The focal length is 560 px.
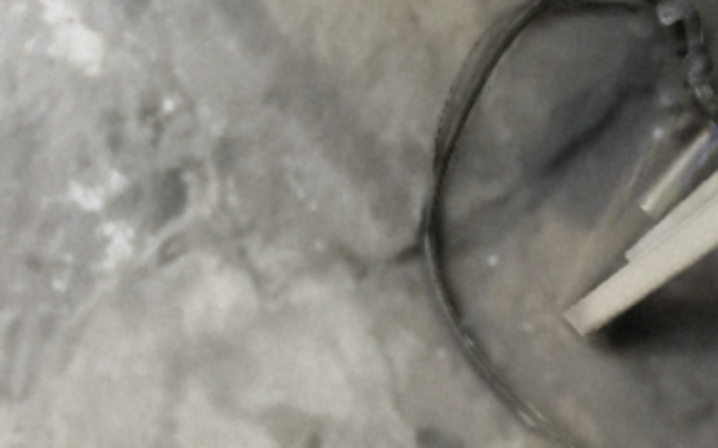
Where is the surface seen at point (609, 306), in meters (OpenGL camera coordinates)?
(0.173, -0.068, -0.418)

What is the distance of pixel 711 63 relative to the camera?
47.6 centimetres

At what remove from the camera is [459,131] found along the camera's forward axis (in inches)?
18.90

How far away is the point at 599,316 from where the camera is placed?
1.387 feet

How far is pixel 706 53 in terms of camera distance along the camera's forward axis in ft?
1.57

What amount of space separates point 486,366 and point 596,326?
8.4 cm

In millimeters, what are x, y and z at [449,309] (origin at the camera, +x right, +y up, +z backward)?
(66, -74, -437)

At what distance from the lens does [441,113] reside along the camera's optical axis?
0.49 m

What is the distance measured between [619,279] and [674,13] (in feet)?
0.69

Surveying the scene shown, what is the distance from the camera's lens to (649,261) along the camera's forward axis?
1.306 feet

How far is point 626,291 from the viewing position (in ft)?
1.34

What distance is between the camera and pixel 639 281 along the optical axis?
0.40 meters

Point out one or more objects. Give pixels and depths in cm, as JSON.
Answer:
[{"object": "cable", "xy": [696, 61], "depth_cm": 47.9}]
